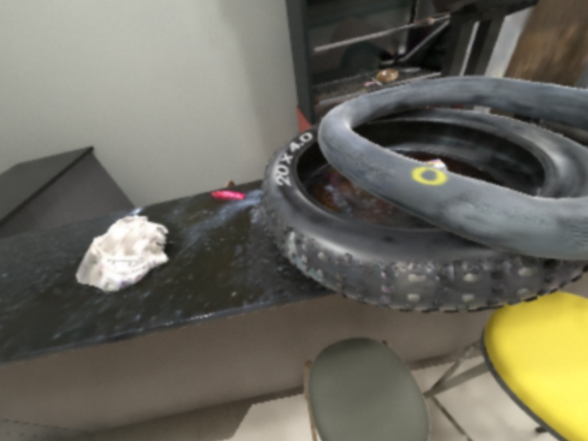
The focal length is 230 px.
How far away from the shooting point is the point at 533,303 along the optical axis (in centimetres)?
59.0

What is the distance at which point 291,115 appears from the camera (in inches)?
74.36

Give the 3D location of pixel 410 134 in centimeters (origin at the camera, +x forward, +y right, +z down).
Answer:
(68.7, 33.5, -24.6)

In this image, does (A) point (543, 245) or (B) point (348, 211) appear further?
(B) point (348, 211)

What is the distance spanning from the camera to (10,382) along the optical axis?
620 mm

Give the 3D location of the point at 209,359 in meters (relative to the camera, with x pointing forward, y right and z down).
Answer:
(0.742, -0.290, 0.477)

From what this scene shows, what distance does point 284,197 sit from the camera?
1.316 feet

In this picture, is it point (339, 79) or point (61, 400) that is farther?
point (339, 79)

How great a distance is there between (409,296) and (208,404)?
1313 mm

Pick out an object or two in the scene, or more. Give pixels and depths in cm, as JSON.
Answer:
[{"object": "black fat tire", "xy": [334, 236], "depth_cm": 31.6}, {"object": "grey inner tube", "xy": [395, 180], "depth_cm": 28.1}, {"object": "bar stool", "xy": [393, 420], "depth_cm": 45.1}, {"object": "white rag", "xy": [140, 246], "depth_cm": 45.8}]

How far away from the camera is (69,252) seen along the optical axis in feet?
1.781

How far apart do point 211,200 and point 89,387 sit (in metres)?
0.810

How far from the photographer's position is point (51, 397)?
738mm

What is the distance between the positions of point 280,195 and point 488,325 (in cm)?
62.3

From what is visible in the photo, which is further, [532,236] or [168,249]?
[168,249]

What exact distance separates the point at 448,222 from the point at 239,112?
1.866 m

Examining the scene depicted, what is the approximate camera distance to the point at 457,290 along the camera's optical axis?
26.4cm

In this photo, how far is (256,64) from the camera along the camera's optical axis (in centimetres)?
163.1
